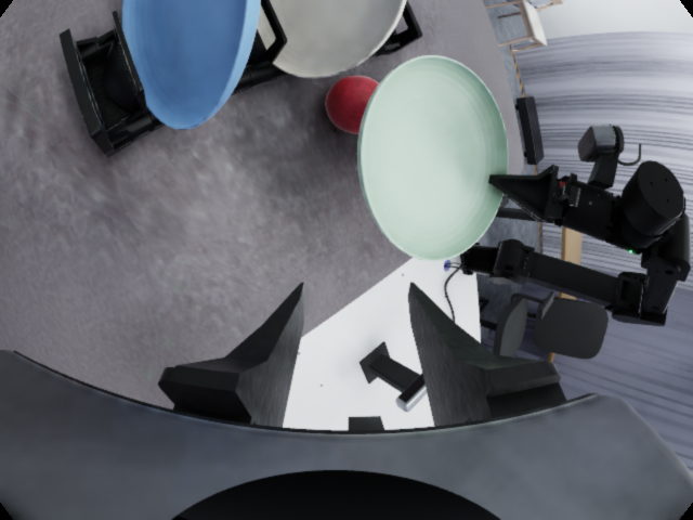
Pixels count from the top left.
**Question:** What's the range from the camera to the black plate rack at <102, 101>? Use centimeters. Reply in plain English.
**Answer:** The z-distance from the camera to the black plate rack at <102, 101> is 18.6 centimeters.

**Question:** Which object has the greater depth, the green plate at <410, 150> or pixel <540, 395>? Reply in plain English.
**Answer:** Seen from the camera, of the green plate at <410, 150> and pixel <540, 395> the further one is the green plate at <410, 150>.

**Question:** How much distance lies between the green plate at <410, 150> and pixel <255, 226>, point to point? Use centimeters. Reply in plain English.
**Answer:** The green plate at <410, 150> and pixel <255, 226> are 19.3 centimeters apart.

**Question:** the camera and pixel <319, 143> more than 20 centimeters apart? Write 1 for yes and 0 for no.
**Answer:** 1

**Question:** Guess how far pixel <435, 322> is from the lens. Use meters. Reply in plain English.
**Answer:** Seen from the camera, pixel <435, 322> lies at a depth of 0.114 meters.

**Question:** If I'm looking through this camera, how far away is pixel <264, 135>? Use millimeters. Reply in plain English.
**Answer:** The z-distance from the camera to pixel <264, 135> is 313 millimeters.

